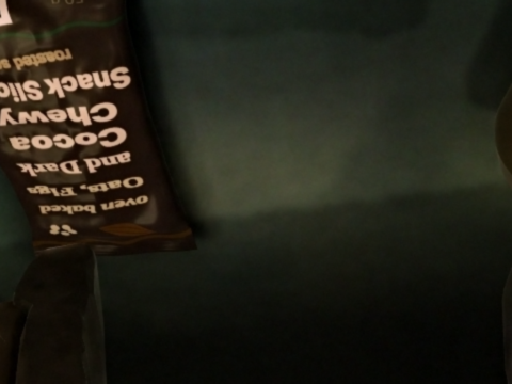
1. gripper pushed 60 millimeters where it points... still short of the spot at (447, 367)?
yes
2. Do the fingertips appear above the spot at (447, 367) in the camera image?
Yes.
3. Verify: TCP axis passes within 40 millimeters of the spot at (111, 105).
no
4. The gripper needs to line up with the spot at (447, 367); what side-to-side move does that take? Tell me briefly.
Estimate: 93 millimeters right.
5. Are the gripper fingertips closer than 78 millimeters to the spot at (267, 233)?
no
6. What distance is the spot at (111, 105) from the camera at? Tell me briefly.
Somewhere near 214 millimeters.
